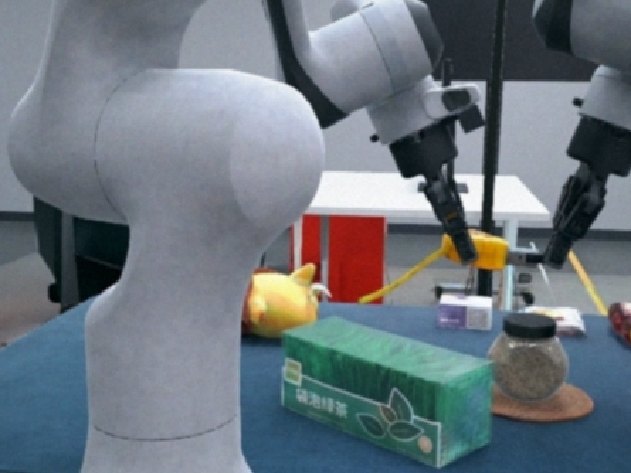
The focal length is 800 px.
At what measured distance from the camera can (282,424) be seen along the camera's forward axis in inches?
36.34

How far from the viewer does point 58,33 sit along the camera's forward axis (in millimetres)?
512

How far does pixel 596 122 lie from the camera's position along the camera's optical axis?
2.914 ft

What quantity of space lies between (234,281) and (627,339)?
33.94 inches

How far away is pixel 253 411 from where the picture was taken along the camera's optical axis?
3.147 ft

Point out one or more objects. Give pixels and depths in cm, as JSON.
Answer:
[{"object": "jar", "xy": [539, 368], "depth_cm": 95.9}, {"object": "yellow tape measure", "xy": [492, 258], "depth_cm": 94.5}, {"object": "green tea bag box", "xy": [394, 414], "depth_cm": 84.6}]

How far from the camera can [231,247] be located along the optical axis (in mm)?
502

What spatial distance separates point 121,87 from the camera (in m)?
0.52

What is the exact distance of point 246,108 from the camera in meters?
0.47

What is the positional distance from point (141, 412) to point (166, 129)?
19.4cm

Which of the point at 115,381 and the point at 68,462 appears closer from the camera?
the point at 115,381

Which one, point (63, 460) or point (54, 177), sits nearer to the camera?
point (54, 177)

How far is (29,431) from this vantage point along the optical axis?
0.90 metres

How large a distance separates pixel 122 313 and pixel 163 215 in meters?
0.08

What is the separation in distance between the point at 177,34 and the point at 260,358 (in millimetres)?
658

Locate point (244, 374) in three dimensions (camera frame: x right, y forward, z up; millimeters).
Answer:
(-96, 1083, -188)

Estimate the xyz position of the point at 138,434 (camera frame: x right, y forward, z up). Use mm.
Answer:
(-120, 540, -134)

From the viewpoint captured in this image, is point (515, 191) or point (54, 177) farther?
point (515, 191)
